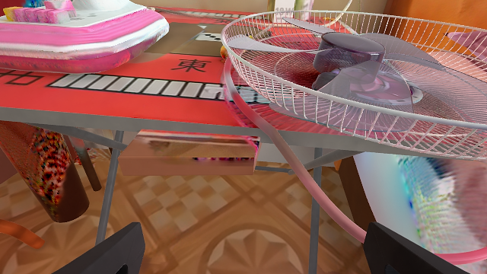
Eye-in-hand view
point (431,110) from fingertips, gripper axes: 0.22 m to the right, 0.02 m down, 0.21 m forward
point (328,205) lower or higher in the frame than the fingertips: higher
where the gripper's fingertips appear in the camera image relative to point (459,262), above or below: above
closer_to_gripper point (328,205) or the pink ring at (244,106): point (328,205)
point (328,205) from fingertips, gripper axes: 0.07 m to the right, 0.06 m down, 0.09 m forward
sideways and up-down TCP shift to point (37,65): 0.27 m to the left, 0.03 m up
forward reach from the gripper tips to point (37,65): 0.26 m
